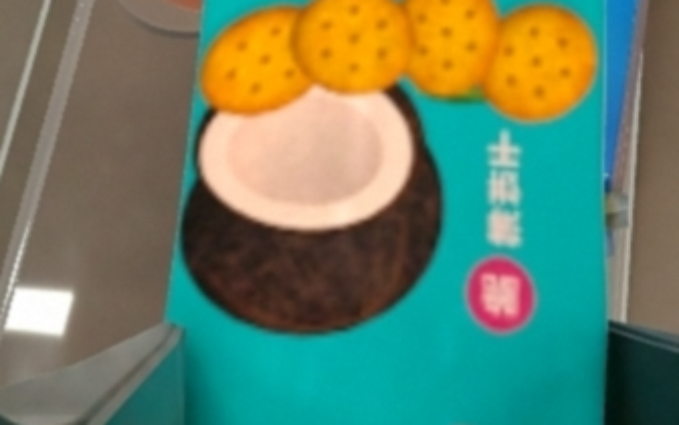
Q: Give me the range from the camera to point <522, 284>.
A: around 12.4 centimetres
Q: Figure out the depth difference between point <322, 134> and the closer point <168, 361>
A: around 2.5 centimetres
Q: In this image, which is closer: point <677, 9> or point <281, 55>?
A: point <281, 55>
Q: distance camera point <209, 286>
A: around 13.0 centimetres
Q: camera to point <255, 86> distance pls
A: around 13.5 centimetres
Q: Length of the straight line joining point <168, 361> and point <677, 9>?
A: around 35.1 centimetres
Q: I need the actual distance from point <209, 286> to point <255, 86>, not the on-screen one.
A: around 2.3 centimetres
